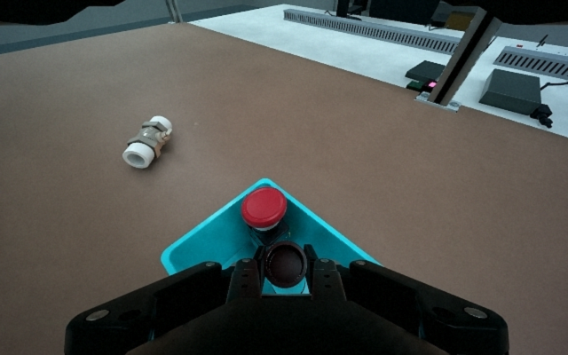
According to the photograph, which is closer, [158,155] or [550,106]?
[158,155]

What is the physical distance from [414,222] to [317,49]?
703 millimetres

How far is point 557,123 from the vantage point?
0.400 metres

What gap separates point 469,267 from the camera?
210 mm

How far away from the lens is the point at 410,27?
90.2cm

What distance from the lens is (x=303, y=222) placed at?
0.181 meters

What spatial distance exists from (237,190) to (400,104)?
0.402 m

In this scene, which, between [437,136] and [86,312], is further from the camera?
[437,136]

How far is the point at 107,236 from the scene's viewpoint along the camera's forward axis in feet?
0.777

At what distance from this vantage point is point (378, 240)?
0.231 meters

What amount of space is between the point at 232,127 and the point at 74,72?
22.71 inches

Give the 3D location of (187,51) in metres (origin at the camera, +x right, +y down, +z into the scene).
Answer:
(-0.336, -0.441, 0.686)

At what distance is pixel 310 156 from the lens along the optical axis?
326 mm

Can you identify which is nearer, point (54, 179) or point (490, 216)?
point (490, 216)

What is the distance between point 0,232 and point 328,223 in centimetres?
40.4

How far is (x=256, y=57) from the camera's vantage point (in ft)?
2.097

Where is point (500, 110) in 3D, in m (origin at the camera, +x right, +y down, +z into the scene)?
(0.478, -0.148, 0.435)
